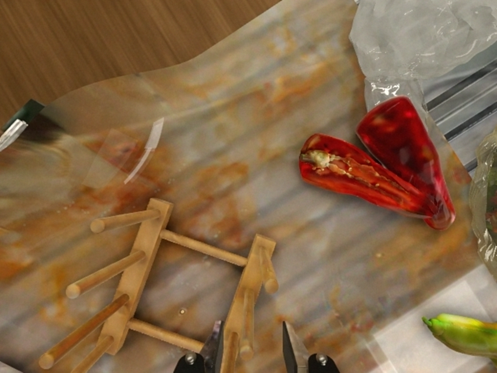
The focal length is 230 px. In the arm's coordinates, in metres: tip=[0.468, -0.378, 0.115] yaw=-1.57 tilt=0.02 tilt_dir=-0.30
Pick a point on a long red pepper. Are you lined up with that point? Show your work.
Long red pepper: at (405, 138)
Where the gripper would land: (251, 284)
Offset right in the image ≈ 0.140 m
Offset up in the image ≈ 0.141 m
Image right, in the arm's axes = (cos(yaw), sin(yaw)) = (cos(-1.57), sin(-1.57)) = (0.001, -1.000)
Image up, in the arm's axes = (-sin(yaw), cos(yaw)) = (1.000, 0.001)
Move = offset right * image right + offset up * image up = 0.140 * (0.001, -1.000) + 0.141 * (1.000, 0.001) = (0.141, -0.140) m
Target = tip + move = (0.468, -0.378) + (0.141, -0.140) = (0.609, -0.518) m
Length of the move = sqrt(0.141^2 + (-0.140)^2) = 0.199 m
Lined up (within 0.02 m)? 0.199 >= 0.02, so no
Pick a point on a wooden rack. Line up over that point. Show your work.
Wooden rack: at (236, 336)
Where the gripper would land: (251, 284)
Offset right in the image ≈ -0.014 m
Offset up in the image ≈ -0.047 m
Image right, in the arm's axes = (cos(yaw), sin(yaw)) = (cos(-1.57), sin(-1.57)) = (0.001, -1.000)
Image up, in the arm's axes = (-sin(yaw), cos(yaw)) = (1.000, 0.001)
Move = offset right * image right + offset up * image up = -0.014 * (0.001, -1.000) + (-0.047) * (1.000, 0.001) = (-0.047, 0.014) m
Target = tip + move = (0.468, -0.378) + (-0.047, 0.014) = (0.421, -0.364) m
Length of the move = sqrt((-0.047)^2 + 0.014^2) = 0.049 m
Lined up before the move (within 0.02 m)? 0.049 >= 0.02, so no
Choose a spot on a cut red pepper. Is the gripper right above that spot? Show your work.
Cut red pepper: at (365, 182)
Where the gripper would land: (251, 284)
Offset right in the image ≈ 0.113 m
Offset up in the image ≈ 0.103 m
Image right, in the arm's axes = (cos(yaw), sin(yaw)) = (cos(-1.57), sin(-1.57)) = (0.001, -1.000)
Image up, in the arm's axes = (-sin(yaw), cos(yaw)) = (1.000, 0.001)
Move = offset right * image right + offset up * image up = 0.113 * (0.001, -1.000) + 0.103 * (1.000, 0.001) = (0.103, -0.113) m
Target = tip + move = (0.468, -0.378) + (0.103, -0.113) = (0.571, -0.491) m
Length of the move = sqrt(0.103^2 + (-0.113)^2) = 0.153 m
Lined up (within 0.02 m)? 0.153 >= 0.02, so no
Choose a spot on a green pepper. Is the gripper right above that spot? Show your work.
Green pepper: at (482, 339)
Where the gripper would land: (251, 284)
Offset right in the image ≈ 0.220 m
Offset up in the image ≈ -0.047 m
Image right, in the arm's axes = (cos(yaw), sin(yaw)) = (cos(-1.57), sin(-1.57)) = (0.001, -1.000)
Image up, in the arm's axes = (-sin(yaw), cos(yaw)) = (1.000, 0.001)
Move = offset right * image right + offset up * image up = 0.220 * (0.001, -1.000) + (-0.047) * (1.000, 0.001) = (-0.047, -0.220) m
Target = tip + move = (0.468, -0.378) + (-0.047, -0.220) = (0.421, -0.598) m
Length of the move = sqrt((-0.047)^2 + (-0.220)^2) = 0.225 m
Lined up (within 0.02 m)? 0.225 >= 0.02, so no
